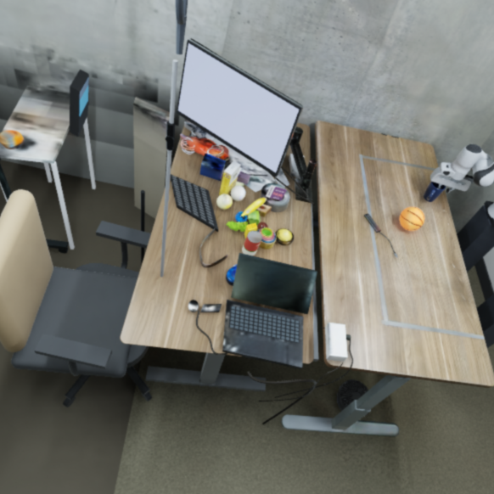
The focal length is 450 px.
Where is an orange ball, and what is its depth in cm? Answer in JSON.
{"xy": [408, 216], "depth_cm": 217.4}
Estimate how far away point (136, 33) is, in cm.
224.8
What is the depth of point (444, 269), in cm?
216.0
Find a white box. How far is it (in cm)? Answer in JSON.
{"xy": [339, 345], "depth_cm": 173.1}
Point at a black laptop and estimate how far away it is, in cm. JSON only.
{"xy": [279, 345], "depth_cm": 176.3}
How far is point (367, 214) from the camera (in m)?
2.236
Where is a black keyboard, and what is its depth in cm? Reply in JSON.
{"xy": [185, 199], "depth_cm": 207.4}
